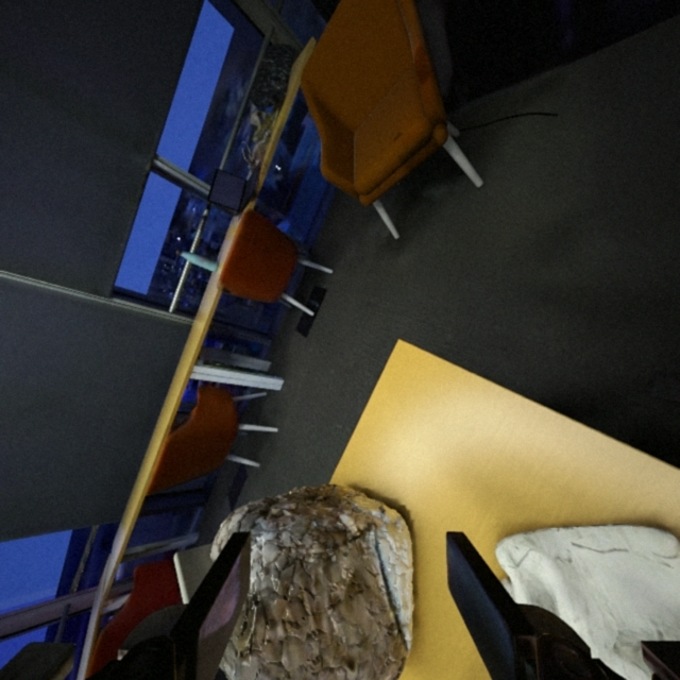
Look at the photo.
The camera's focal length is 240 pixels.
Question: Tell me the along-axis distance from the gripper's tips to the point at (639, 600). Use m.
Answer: 0.064 m

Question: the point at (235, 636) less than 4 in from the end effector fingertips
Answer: no

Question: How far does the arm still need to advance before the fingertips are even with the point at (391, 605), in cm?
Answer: 14.0 cm

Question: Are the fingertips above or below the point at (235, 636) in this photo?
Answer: above

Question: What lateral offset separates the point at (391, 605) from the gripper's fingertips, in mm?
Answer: 46 mm to the right

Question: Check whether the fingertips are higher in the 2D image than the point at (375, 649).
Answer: yes

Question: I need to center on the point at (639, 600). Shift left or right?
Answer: right

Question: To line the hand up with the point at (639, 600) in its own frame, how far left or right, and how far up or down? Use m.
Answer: 0.199 m to the right and 0.084 m down

